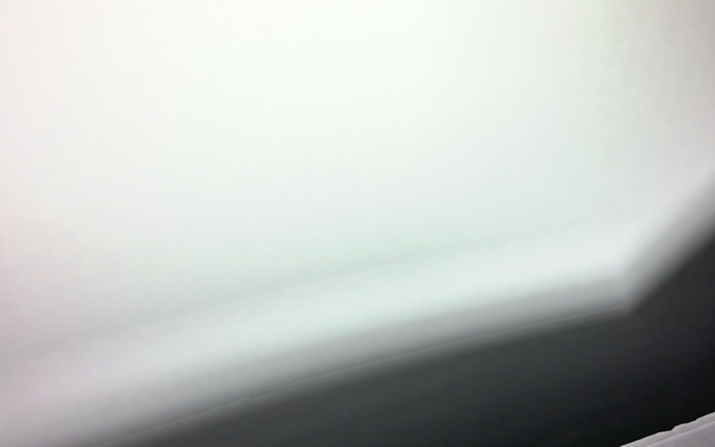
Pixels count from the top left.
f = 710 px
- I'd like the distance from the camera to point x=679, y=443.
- About 9.7 inches from the camera.
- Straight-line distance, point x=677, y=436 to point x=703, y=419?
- I'd say 1.1 inches.
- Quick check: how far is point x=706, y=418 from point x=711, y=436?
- Somewhere around 0.9 inches.
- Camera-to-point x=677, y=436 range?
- Somewhere near 9.8 inches.
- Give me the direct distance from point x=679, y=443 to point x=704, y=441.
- Somewhere around 0.4 inches.
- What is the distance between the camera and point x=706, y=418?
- About 10.6 inches.
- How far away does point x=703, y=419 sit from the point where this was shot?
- Looks like 10.6 inches.
